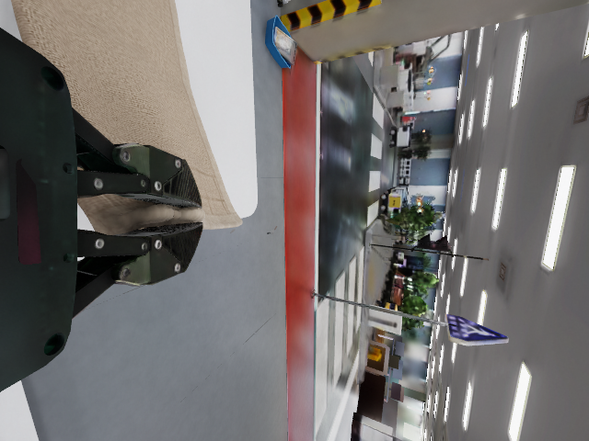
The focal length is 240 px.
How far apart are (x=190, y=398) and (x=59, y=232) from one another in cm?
184.6

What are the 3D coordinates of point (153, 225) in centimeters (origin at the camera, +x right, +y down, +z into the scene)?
(-9.5, 0.3, 16.3)

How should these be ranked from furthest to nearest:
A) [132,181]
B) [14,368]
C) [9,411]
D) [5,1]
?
[9,411] → [5,1] → [132,181] → [14,368]

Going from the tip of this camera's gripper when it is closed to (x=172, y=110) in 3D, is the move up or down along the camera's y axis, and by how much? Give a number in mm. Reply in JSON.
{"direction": "up", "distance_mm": 115}

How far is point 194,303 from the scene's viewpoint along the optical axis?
143.9 centimetres

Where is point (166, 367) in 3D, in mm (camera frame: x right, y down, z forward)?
(-684, 787, 1297)

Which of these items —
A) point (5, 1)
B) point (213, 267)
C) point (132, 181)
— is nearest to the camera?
point (132, 181)

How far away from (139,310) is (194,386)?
2.268 feet

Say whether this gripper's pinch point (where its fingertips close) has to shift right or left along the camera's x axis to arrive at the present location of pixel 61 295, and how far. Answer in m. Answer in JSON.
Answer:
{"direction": "right", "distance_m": 0.018}

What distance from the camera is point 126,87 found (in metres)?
0.217

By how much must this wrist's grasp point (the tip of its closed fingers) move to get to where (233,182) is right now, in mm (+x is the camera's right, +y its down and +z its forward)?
(-44, -74, 296)

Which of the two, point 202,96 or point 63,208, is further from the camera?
point 202,96

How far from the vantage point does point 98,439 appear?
1027mm

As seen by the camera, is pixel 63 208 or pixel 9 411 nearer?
pixel 63 208

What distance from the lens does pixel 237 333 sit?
183.4 centimetres

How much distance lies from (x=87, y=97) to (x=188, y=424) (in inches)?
75.03

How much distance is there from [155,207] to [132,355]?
4.418 feet

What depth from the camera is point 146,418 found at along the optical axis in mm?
1219

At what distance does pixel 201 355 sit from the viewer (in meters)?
1.516

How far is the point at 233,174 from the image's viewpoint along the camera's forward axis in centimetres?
49.3

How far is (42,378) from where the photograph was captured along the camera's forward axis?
0.854 meters

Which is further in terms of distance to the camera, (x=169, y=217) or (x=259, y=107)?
(x=259, y=107)

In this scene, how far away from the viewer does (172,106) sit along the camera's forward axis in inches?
10.50

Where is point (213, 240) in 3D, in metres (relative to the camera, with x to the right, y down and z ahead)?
(-0.510, 0.125, 1.541)

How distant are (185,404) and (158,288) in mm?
771

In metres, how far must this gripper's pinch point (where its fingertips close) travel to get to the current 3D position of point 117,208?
0.055

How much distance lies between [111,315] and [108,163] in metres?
1.246
